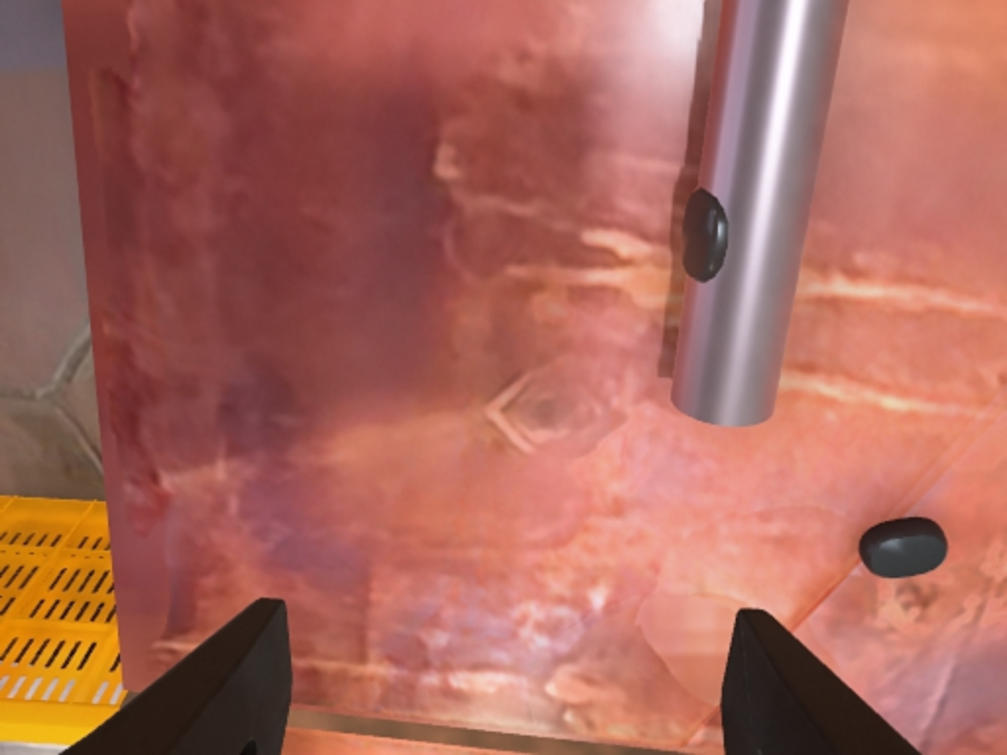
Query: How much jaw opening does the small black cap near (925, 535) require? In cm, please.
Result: 2.0cm.
